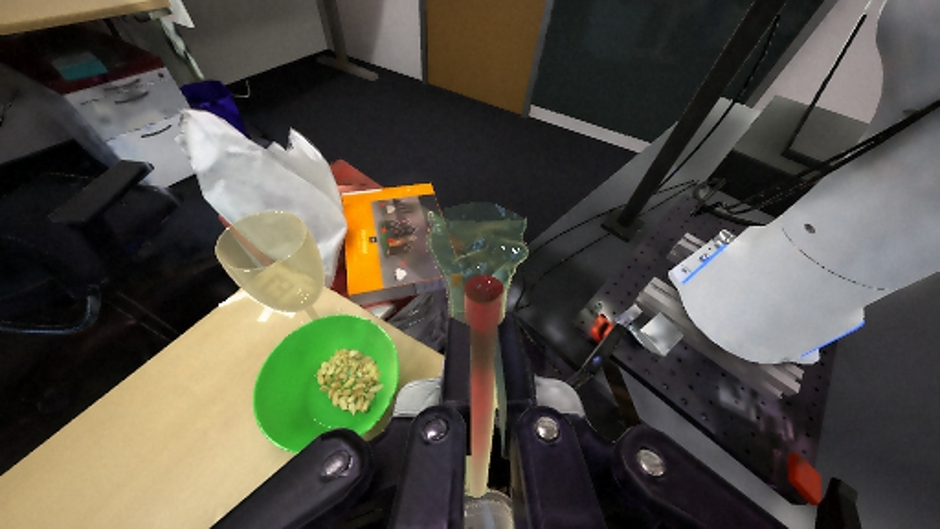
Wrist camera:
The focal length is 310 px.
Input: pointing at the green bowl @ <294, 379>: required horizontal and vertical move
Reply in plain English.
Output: The alignment correction needed for the green bowl @ <294, 379> in the gripper's frame is 22.7 cm left and 24.5 cm down.
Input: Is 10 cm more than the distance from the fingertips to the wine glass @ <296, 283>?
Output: nope
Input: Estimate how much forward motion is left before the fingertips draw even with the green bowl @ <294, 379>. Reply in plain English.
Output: Only counting the approach direction, the green bowl @ <294, 379> is forward of the fingertip plane by 18.6 cm.
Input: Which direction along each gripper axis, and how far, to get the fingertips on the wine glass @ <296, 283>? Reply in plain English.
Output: The hand-frame displacement from the fingertips to the wine glass @ <296, 283> is 17.6 cm left, 9.2 cm down and 17.3 cm forward.
